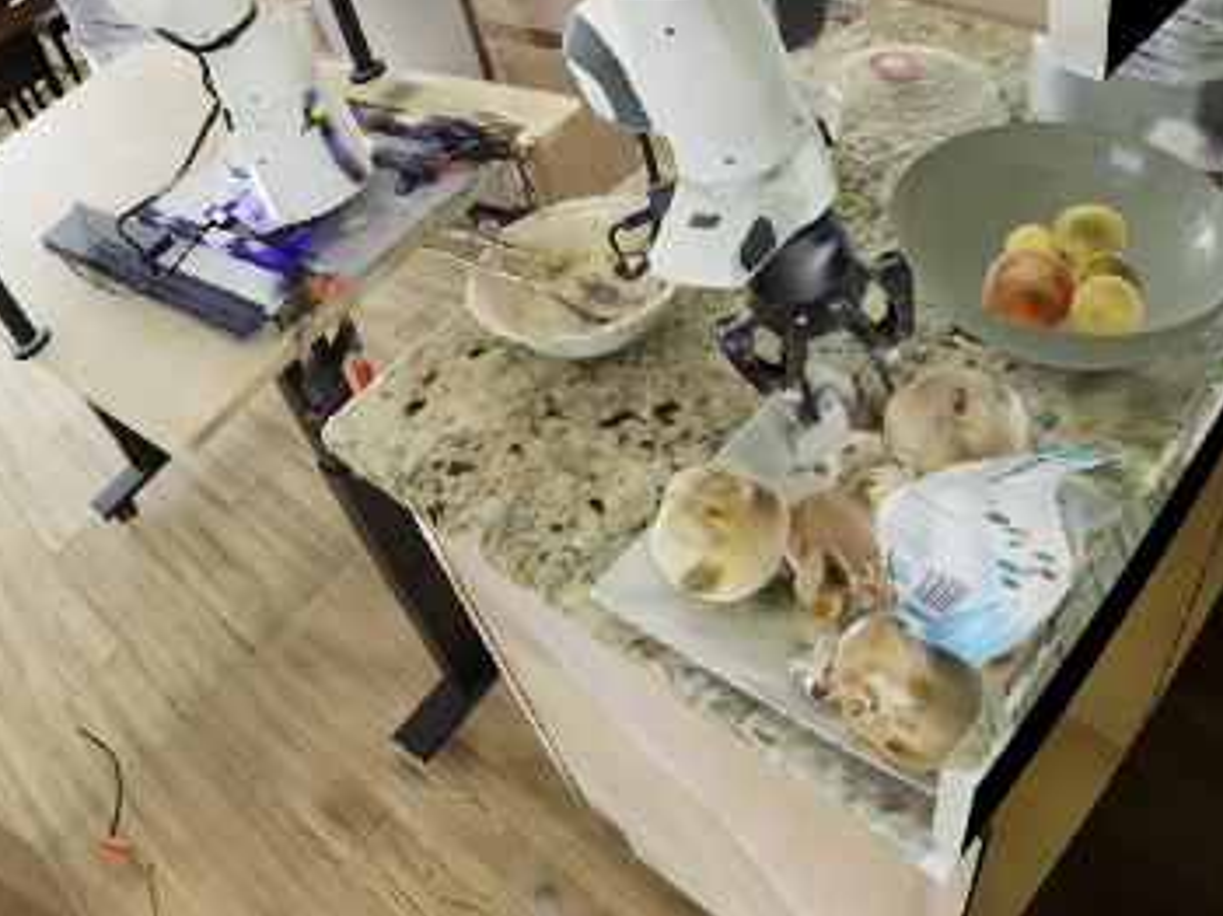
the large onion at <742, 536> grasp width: 0.088 meters
